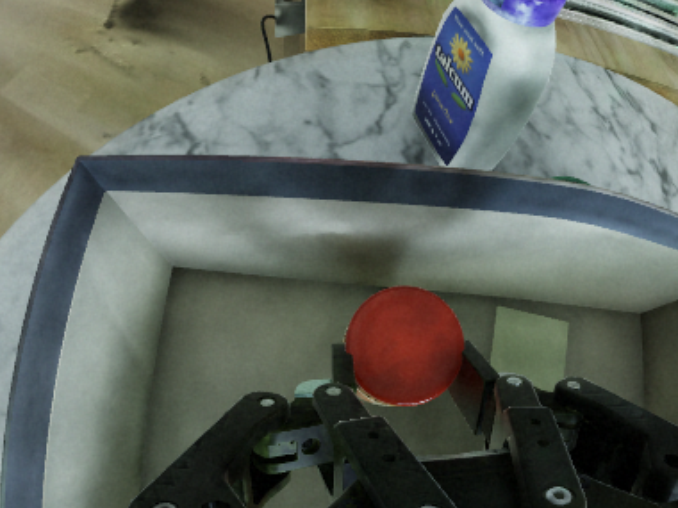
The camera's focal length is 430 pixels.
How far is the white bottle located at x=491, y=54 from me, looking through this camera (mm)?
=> 172 mm.
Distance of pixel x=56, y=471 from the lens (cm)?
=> 11.4 cm.
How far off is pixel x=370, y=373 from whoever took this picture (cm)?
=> 14.7 cm.
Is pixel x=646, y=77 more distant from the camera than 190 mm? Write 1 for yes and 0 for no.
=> 1
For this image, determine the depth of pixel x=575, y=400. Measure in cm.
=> 10.8 cm.
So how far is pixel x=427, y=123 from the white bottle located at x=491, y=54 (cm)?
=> 8.7 cm.
